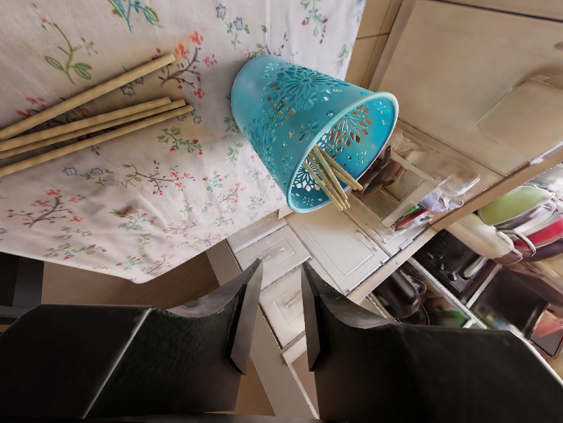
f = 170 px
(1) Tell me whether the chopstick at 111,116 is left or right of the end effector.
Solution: left
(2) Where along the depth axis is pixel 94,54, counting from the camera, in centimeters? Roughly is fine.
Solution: 13 cm
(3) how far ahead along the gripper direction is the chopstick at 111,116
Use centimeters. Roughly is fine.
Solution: 9 cm
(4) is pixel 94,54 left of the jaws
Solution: yep
